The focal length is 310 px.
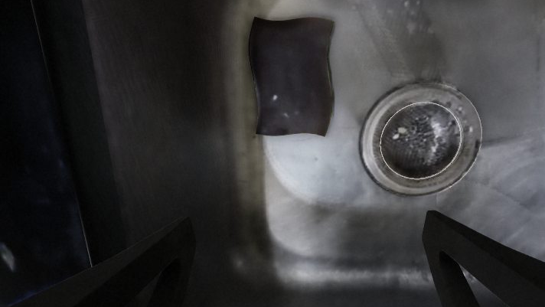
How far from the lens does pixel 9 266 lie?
0.474 feet

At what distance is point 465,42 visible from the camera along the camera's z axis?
26.2cm

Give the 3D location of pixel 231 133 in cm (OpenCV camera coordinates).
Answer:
(-3.7, -1.8, 29.8)

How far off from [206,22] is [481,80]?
0.816 ft

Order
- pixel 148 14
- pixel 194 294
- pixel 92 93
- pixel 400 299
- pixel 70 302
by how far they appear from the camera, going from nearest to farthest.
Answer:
pixel 70 302, pixel 92 93, pixel 148 14, pixel 194 294, pixel 400 299

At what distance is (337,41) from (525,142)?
210 mm

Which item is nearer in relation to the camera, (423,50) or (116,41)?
(116,41)

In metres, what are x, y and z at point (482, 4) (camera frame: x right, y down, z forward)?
(0.183, -0.129, 0.250)

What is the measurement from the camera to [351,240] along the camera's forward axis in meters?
0.33

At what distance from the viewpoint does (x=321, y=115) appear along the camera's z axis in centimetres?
29.0

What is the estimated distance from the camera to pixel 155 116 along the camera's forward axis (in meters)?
0.18

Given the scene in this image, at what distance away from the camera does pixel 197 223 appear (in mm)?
242

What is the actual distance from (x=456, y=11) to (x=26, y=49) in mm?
295

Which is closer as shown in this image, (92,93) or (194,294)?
(92,93)

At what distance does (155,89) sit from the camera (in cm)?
18.2

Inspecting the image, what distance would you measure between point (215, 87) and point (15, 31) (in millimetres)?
160

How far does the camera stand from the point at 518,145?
281 millimetres

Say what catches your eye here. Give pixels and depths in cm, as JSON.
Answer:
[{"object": "dark scouring sponge", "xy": [285, 97], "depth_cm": 29.0}, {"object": "steel drain strainer", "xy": [400, 131], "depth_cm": 31.3}]
